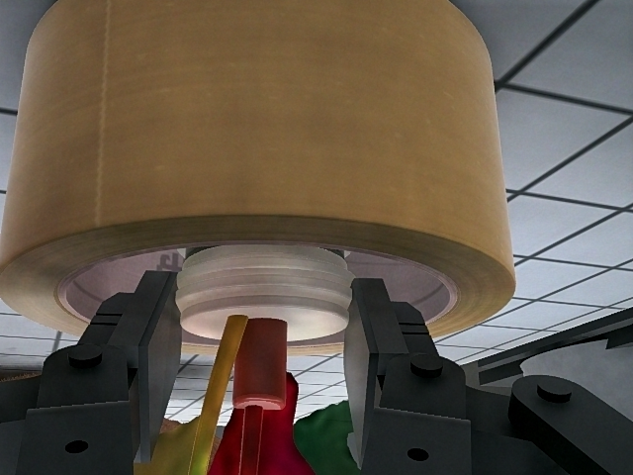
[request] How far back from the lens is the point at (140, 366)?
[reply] In camera coordinates, the point at (140, 366) has a depth of 12.1 centimeters.
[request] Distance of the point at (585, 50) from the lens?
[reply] Along the camera's viewing axis, the point at (585, 50) is 14.9 centimeters out.
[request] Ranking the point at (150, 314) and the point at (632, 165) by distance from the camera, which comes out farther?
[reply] Of the point at (150, 314) and the point at (632, 165), the more distant from the viewpoint is the point at (632, 165).
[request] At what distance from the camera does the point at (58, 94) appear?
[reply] The point at (58, 94) has a depth from the camera of 12.1 centimeters.
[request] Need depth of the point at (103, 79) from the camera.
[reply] The point at (103, 79) lies at roughly 11.5 centimeters from the camera.
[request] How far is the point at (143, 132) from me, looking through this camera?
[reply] From the viewpoint of this photo, the point at (143, 132) is 10.9 centimeters away.
